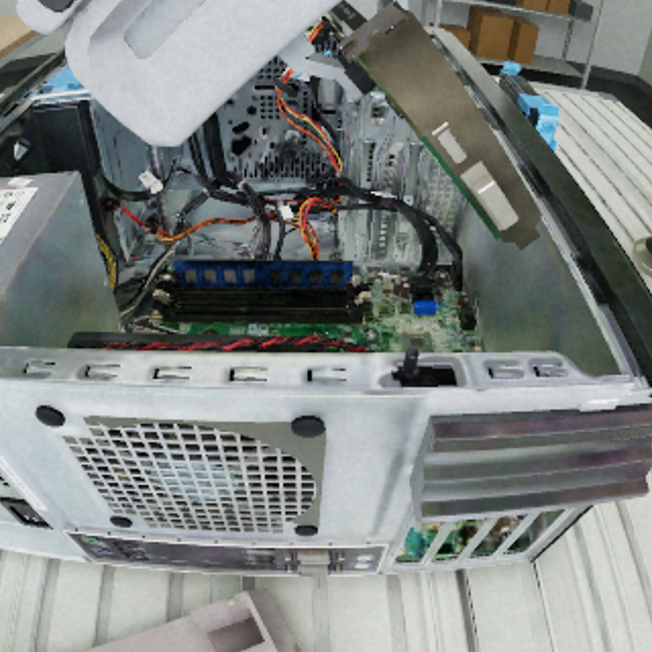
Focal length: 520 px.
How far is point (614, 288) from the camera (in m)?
0.179
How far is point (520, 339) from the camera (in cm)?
30.6
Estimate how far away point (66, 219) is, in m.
0.242
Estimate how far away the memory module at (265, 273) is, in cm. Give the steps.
True size ≈ 13.3 cm
Opposite edges: (175, 273), (352, 273)
Apparent size = 352 - 175 = 177 px
Distance from the camera = focal length * true size / apparent size = 520 * 13.3 / 177 = 39.1 cm
